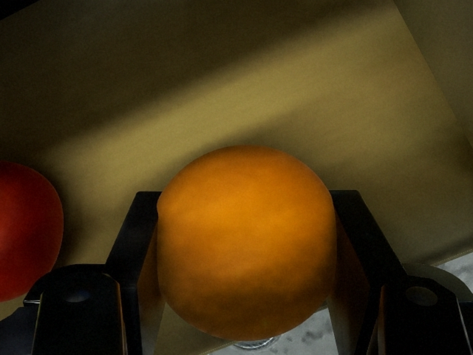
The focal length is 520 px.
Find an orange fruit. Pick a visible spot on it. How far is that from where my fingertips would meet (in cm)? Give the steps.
Where the fingertips would meet: at (246, 231), depth ≈ 12.2 cm
Orange fruit: at (230, 203), depth ≈ 9.5 cm
Ahead = object depth - fingertip depth = 9.5 - 12.2 = -2.7 cm
Right of the fingertips ≈ -0.3 cm
Down from the fingertips ≈ -0.8 cm
Straight-line distance = √(ahead² + right² + down²) = √((-2.7)² + (-0.3)² + (-0.8)²) = 2.8 cm
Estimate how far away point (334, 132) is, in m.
0.15
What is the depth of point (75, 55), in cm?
17.9
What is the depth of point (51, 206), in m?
0.15
